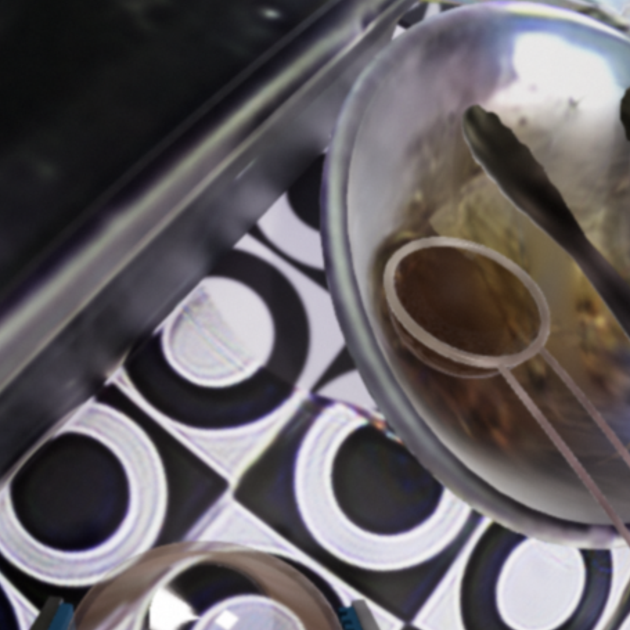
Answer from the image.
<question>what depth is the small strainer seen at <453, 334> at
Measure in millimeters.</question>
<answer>Approximately 265 millimeters.</answer>
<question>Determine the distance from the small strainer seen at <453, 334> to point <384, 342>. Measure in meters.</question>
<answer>Approximately 0.045 meters.</answer>
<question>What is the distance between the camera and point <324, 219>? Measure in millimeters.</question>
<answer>Approximately 179 millimeters.</answer>
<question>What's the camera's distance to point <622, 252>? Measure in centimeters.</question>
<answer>Approximately 29.2 centimeters.</answer>
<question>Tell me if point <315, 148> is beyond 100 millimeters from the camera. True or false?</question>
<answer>True.</answer>
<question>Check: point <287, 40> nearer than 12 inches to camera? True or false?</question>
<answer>True.</answer>
